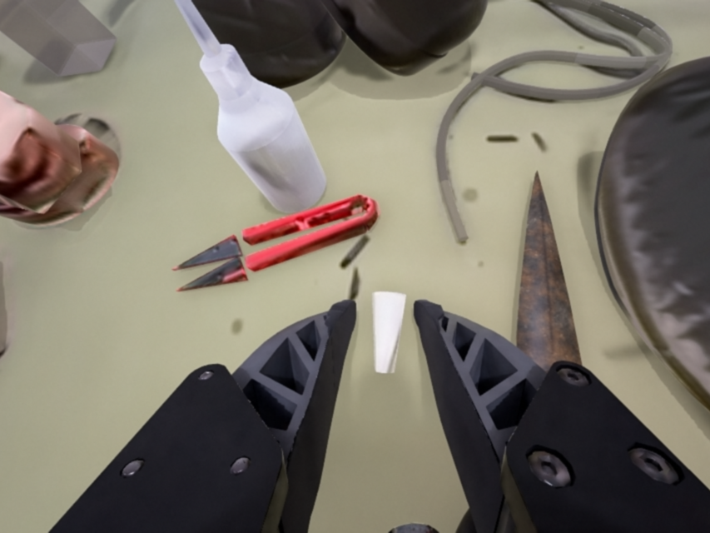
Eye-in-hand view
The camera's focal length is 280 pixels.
### Compute the norm of the vector from the shoelace at x=611, y=61 to the small white tapered strip at x=389, y=322. Report lengths in inches. Round it. Reply in plain English.
It comes to 8 in.

### Range to the red thread snips at x=299, y=245? Report lengths in inches. Round it. Reply in plain English.
Estimated at 6 in.

### Could you check which is nearer to the camera, the white glue bottle at x=275, y=133 or the shoelace at x=611, y=61? Reply in plain English.
The white glue bottle, by the look of it.

### Tell me the distance from the viewpoint to the small white tapered strip at x=389, y=322. Report lengths in inches. Round it. Reply in plain English.
It's roughly 5 in from the lens.

### What's the distance from my viewpoint to the large scissors at x=548, y=339? Report lengths in inches. Round it. Reply in plain English.
4 in, roughly.

### Distance, the white glue bottle at x=275, y=133 to the large scissors at x=548, y=339? Report lengths in inches. Round it. Reply in plain English.
5 in

### What's the depth to the spot at pixel x=187, y=13? Report lengths in inches. Round it. Reply in plain English.
Approximately 4 in.

